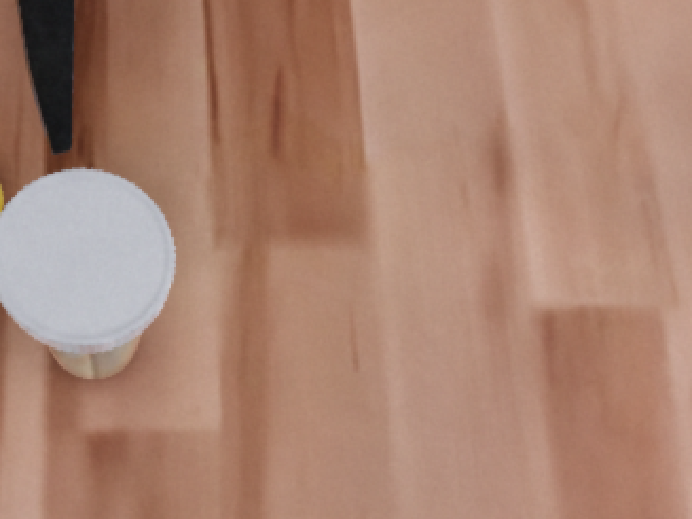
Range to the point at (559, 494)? approximately 16.2 centimetres
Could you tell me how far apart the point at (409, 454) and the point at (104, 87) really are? approximately 12.7 centimetres
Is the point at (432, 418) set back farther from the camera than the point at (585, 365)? no
